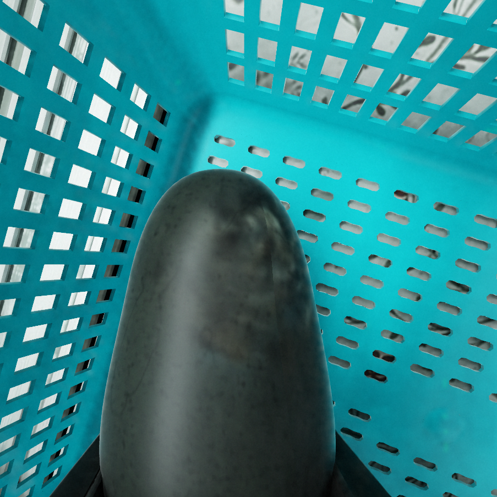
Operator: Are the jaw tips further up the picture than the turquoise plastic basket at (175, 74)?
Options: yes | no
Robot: no
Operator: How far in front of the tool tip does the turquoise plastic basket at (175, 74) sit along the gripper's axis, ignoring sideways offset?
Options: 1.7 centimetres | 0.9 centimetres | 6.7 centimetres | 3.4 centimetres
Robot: 6.7 centimetres
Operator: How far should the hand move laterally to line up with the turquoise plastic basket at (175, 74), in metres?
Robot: 0.015 metres left
